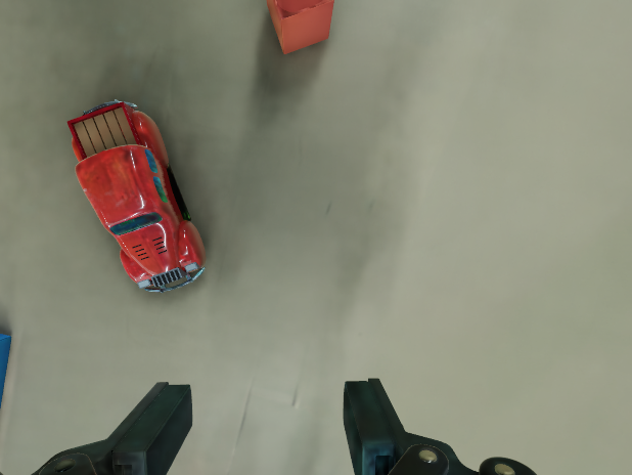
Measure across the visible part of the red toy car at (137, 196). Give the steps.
True span ≈ 5.2 cm
Endpoints: (96, 213), (176, 181)
Span in pixels = sqrt((176 - 96)^2 + (213 - 181)^2) = 86 px
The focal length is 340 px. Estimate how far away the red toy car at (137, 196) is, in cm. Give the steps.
Distance from the camera = focal length * true span / span in pixels = 340 * 5.2 / 86 = 20.6 cm
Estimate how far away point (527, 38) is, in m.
0.229
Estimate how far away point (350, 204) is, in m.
0.238
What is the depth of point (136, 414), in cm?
12.6
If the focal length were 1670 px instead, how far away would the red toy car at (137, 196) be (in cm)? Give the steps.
Distance from the camera = focal length * true span / span in pixels = 1670 * 5.2 / 86 = 101.0 cm
